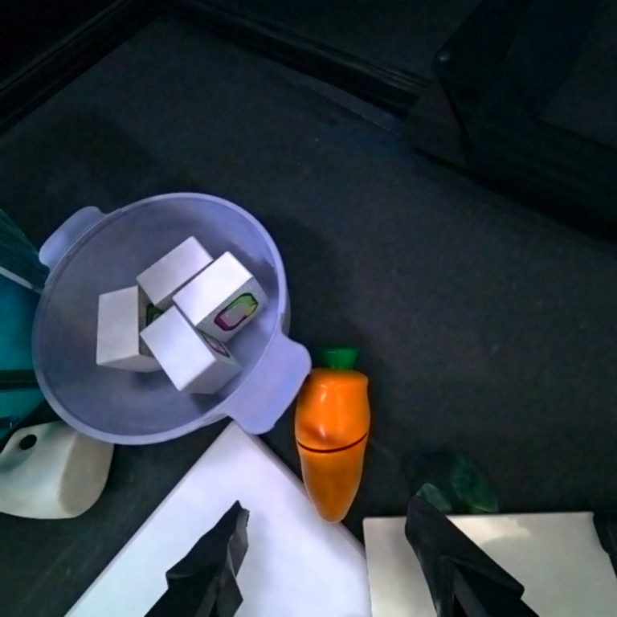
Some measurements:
[request] I'm trying to figure out if point [86, 55] or the white rectangular block at pixel [211, 360] is closer to the camera. Which?
[reply] the white rectangular block at pixel [211, 360]
[request] I'm trying to figure out if point [354, 385] or point [206, 239] is closer to the camera. Which?
[reply] point [354, 385]
[request] Estimate the distance from the camera to point [64, 520].
[reply] 14.9 cm
[request] Say the depth of point [94, 269].
[reply] 15.0 cm
[request] distance camera point [178, 287]
[reply] 13.8 cm
[request] In three-dimensional space, how far apart are the white rectangular block at pixel [211, 360] and point [86, 55]?
[reply] 37.3 cm
[request] What distance is point [104, 275] from the camera at?
[reply] 15.8 cm
